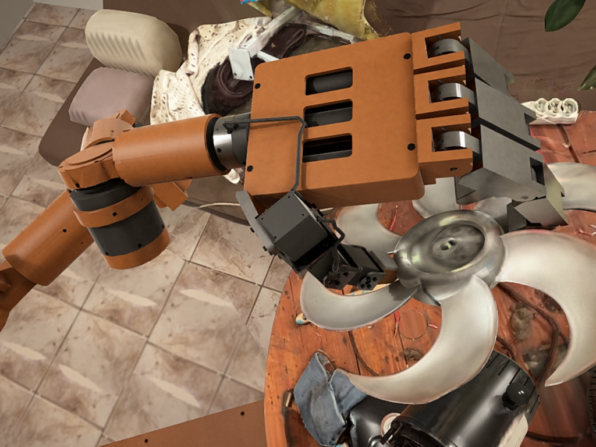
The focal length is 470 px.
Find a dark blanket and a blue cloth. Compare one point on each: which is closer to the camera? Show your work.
Dark blanket: at (231, 89), depth ≈ 136.6 cm
Blue cloth: at (312, 397), depth ≈ 79.7 cm
Depths: 79.7 < 136.6
Closer: blue cloth
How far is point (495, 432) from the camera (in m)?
0.445
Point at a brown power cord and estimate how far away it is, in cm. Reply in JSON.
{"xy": [546, 364], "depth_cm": 76.7}
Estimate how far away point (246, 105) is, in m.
1.375
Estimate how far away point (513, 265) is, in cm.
38.5
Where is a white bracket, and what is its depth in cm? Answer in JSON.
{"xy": [254, 49], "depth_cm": 137.3}
